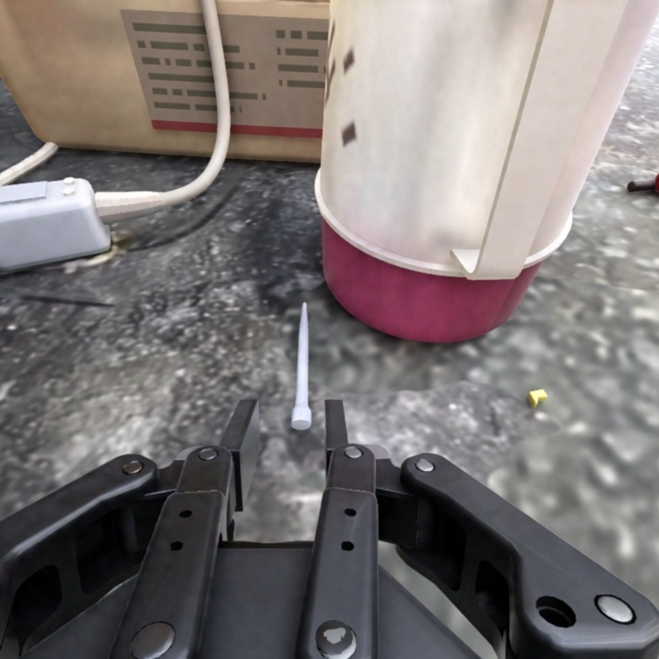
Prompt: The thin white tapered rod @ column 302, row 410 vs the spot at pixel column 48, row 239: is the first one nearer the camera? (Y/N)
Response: Y

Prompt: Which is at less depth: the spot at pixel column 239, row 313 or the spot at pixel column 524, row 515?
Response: spot at pixel column 524, row 515

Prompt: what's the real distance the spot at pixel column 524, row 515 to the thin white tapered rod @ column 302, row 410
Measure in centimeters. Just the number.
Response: 13.4

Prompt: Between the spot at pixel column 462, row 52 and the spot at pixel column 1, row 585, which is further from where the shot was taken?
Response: spot at pixel column 462, row 52

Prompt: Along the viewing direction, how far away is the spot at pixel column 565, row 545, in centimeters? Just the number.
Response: 8.4

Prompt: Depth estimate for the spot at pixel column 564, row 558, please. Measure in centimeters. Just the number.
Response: 8.1

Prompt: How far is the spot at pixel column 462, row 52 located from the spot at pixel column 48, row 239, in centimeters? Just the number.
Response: 27.0

